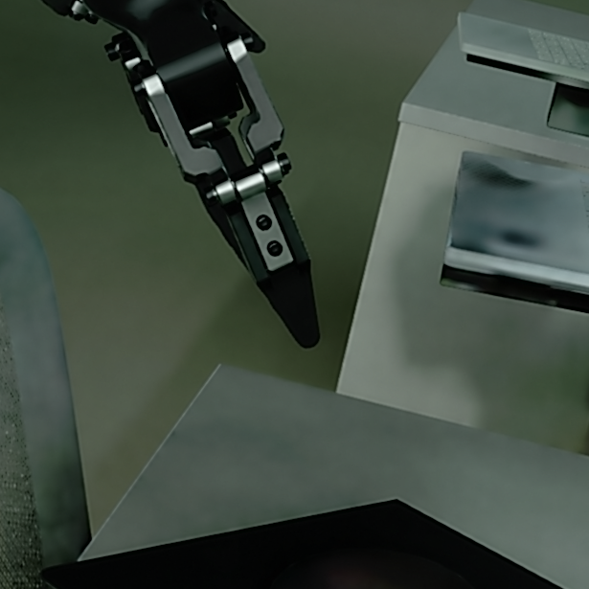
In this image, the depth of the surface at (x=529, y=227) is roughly 130 centimetres.
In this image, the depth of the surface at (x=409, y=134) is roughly 265 centimetres.
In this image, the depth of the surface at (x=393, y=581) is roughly 84 centimetres.
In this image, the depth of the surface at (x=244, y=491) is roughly 107 centimetres.
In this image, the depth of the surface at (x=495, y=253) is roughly 121 centimetres.
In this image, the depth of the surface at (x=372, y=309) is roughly 271 centimetres.
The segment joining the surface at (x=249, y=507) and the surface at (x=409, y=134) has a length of 164 centimetres.
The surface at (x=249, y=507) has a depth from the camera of 105 centimetres.
